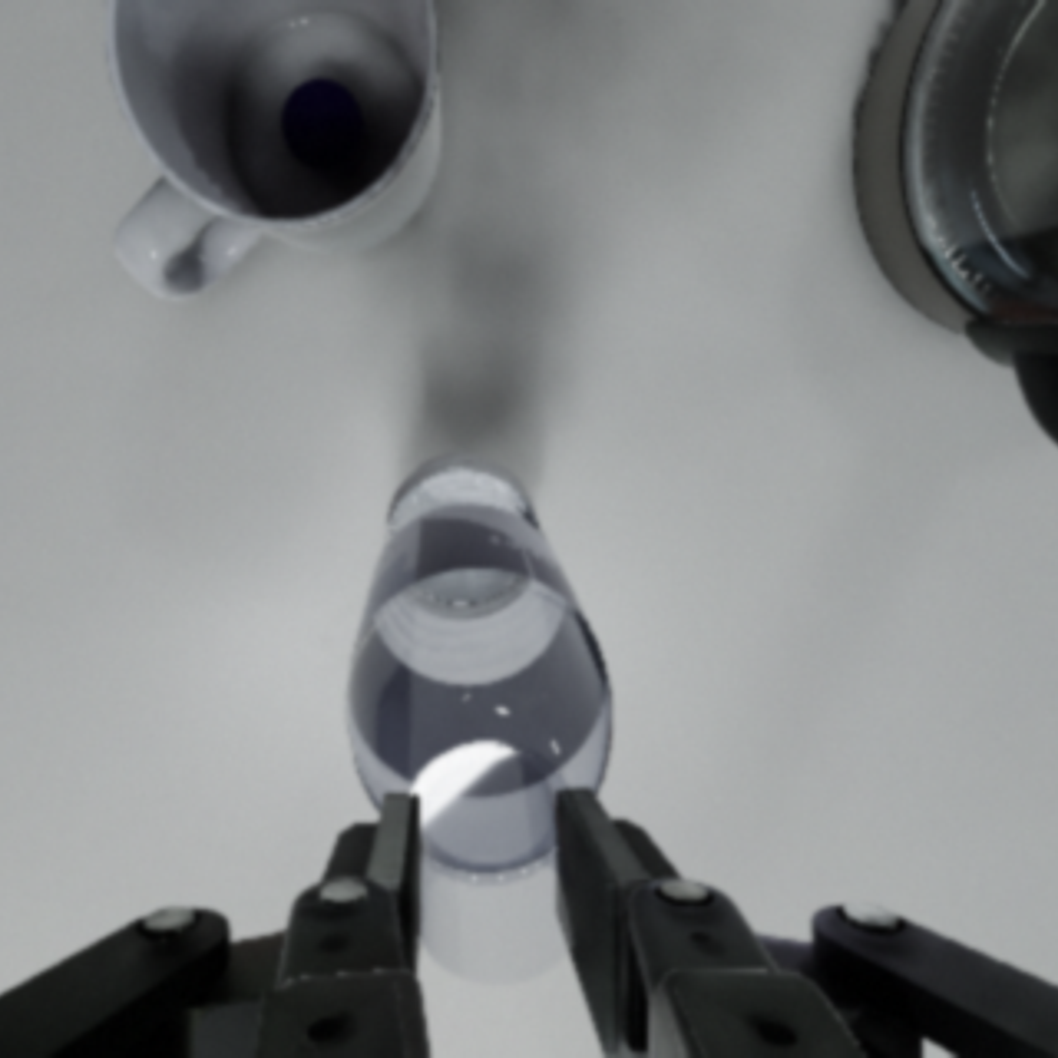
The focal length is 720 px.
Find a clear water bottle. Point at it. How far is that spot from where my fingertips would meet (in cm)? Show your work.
Where the fingertips would meet: pixel (490, 853), depth: about 12.8 cm
Clear water bottle: pixel (431, 659), depth: about 14.2 cm
Forward = object depth - fingertip depth = 14.2 - 12.8 = 1.4 cm
Right of the fingertips: about -1.1 cm
Down from the fingertips: about -3.1 cm
Total distance = sqrt(forward^2 + right^2 + down^2) = sqrt(1.4^2 + (-1.1)^2 + (-3.1)^2) = 3.6 cm
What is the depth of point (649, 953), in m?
0.072
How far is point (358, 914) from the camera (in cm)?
7.9
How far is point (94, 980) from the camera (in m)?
0.069
